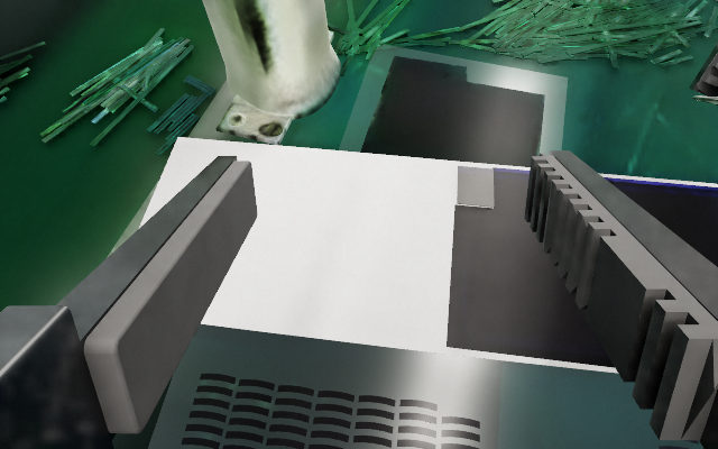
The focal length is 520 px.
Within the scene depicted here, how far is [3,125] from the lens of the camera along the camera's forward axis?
320 mm

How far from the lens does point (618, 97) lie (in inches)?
12.28

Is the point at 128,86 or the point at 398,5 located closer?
the point at 128,86

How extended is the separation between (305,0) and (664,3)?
25.6 centimetres

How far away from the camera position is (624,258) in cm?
5.8

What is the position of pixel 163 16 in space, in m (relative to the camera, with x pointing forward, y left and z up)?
(0.376, 0.142, 0.151)

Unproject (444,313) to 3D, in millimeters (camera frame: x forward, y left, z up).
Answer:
(236, -39, -41)

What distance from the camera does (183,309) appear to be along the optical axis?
0.063 m

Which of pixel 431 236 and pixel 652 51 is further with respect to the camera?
pixel 652 51

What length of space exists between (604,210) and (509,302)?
0.580ft

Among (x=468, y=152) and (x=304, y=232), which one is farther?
(x=468, y=152)

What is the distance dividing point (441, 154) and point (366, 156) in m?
0.042

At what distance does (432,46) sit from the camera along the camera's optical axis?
339 mm

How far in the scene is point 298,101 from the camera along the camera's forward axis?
0.300 m

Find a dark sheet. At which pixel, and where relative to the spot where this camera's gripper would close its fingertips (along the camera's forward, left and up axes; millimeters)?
(442,122), offset (203, -42, 52)

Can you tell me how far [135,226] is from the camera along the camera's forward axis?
26.7 centimetres

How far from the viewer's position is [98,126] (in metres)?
0.318

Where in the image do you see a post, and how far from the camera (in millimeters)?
(282, 38), 264 millimeters

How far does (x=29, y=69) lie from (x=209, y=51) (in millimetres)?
119
